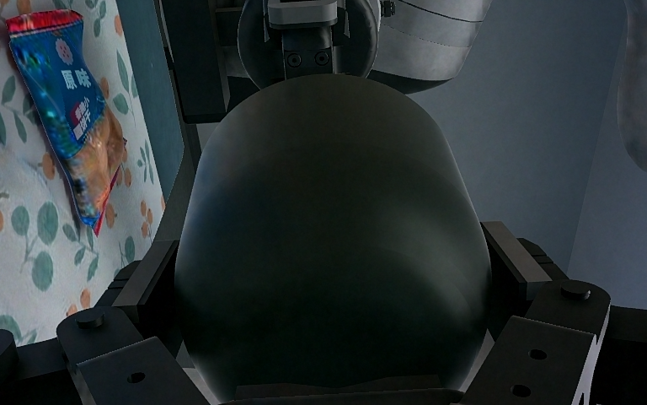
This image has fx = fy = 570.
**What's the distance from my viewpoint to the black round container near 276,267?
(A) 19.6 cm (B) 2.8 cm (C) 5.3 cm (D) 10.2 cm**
D

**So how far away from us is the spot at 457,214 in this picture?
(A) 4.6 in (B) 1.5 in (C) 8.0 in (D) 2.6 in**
A

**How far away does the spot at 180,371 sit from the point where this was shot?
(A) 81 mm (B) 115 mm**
A

